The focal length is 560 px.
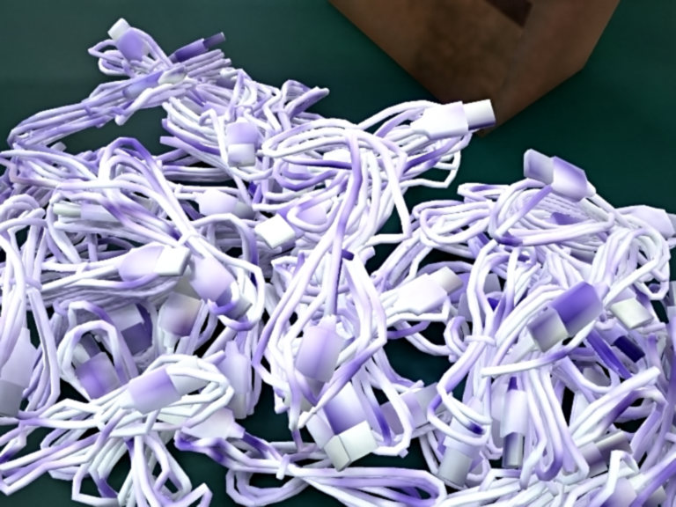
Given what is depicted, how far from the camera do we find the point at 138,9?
0.37 metres

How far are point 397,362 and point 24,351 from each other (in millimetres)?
157

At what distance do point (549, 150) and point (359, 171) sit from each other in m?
0.18

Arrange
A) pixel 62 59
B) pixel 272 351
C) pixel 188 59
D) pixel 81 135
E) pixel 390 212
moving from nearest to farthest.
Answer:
1. pixel 272 351
2. pixel 390 212
3. pixel 188 59
4. pixel 81 135
5. pixel 62 59

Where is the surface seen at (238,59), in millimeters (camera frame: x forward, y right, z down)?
(347, -62, -121)

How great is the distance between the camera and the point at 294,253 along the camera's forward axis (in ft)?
0.79

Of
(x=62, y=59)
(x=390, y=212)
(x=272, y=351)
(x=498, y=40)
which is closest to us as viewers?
(x=272, y=351)

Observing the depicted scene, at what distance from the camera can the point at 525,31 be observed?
25.4cm

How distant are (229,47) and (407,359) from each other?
0.23 meters

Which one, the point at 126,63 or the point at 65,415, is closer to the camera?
the point at 65,415

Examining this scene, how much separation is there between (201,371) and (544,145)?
0.23 metres

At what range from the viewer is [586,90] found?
0.34 meters

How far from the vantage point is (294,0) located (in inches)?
14.63

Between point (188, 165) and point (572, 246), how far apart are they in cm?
20.4

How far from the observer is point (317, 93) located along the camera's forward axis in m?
0.29

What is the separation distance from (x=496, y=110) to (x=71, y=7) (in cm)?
28.1

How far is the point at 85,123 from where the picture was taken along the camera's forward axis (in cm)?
27.8

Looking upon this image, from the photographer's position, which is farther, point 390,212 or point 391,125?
point 391,125

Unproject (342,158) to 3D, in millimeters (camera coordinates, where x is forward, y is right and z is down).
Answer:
(251, 2, -43)

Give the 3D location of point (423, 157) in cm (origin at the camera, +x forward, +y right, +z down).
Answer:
(23.4, 3.6, -4.0)

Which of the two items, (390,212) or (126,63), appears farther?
(126,63)

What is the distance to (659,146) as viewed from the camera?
1.056 feet

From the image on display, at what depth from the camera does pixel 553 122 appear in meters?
0.33
